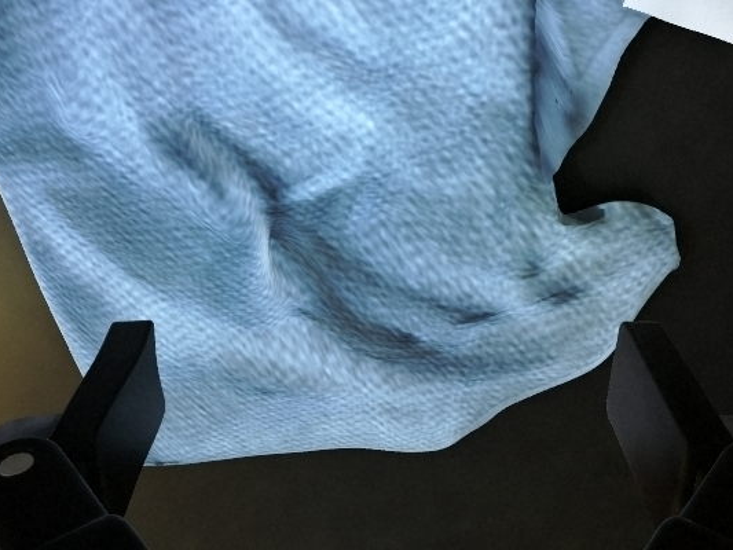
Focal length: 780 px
In this image, the depth of the surface at (568, 385) is roughly 395 millimetres.
The distance between the lens and the surface at (697, 472) is 112 millimetres.
Of the surface at (101, 358) and the surface at (172, 477), the lower depth value goes to the surface at (101, 358).
